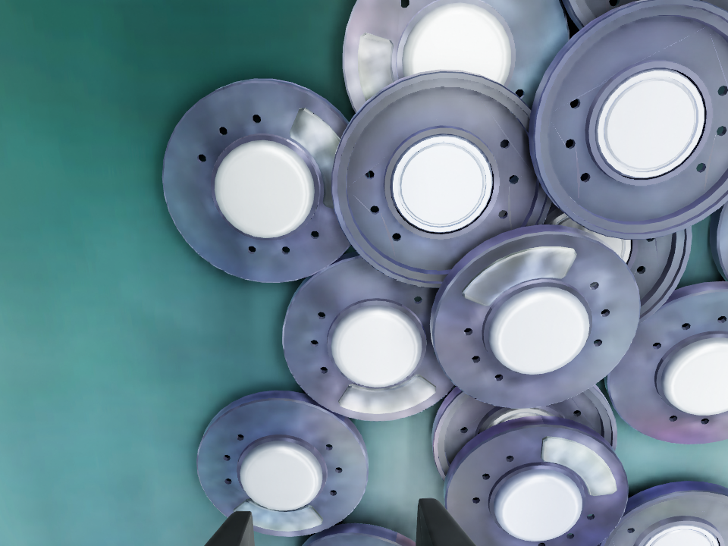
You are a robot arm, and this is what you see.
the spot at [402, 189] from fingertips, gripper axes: right: 1.2 cm, up: 5.2 cm, forward: 2.5 cm
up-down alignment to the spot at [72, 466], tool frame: down: 1.6 cm
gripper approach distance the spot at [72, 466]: 3.7 cm
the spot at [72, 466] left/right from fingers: left: 6.0 cm
